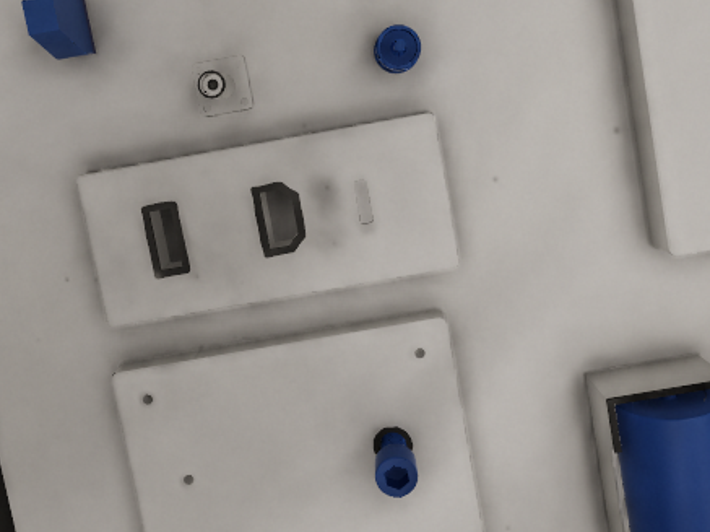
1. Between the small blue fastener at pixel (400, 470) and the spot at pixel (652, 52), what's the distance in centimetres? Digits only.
14.9
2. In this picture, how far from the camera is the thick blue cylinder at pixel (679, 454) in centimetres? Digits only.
20.0
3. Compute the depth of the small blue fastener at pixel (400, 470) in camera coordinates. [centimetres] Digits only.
21.3
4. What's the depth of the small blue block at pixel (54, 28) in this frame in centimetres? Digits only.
17.7
